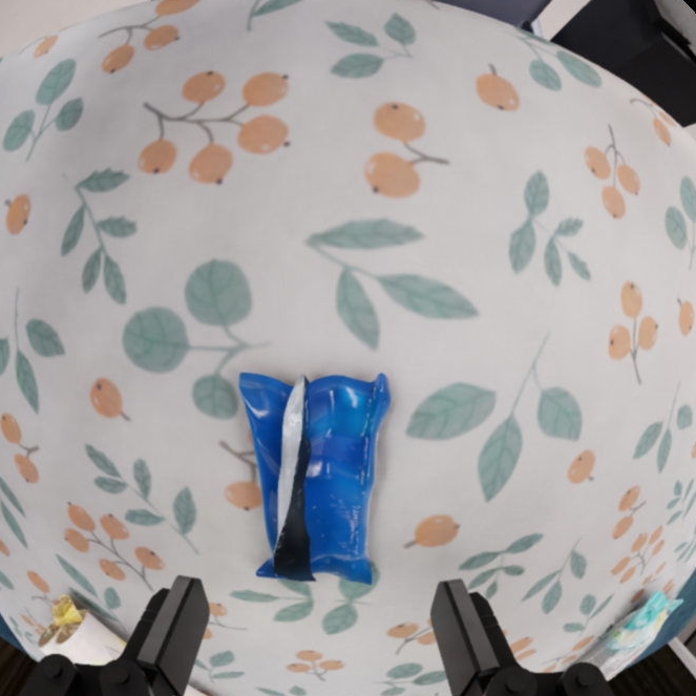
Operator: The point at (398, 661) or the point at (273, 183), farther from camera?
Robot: point at (398, 661)
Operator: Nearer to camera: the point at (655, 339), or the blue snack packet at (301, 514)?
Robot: blue snack packet at (301, 514)
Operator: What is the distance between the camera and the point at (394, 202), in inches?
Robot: 5.5
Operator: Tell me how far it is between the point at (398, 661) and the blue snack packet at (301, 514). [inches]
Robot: 7.7
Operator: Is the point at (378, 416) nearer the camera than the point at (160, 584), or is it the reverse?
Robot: point at (378, 416)
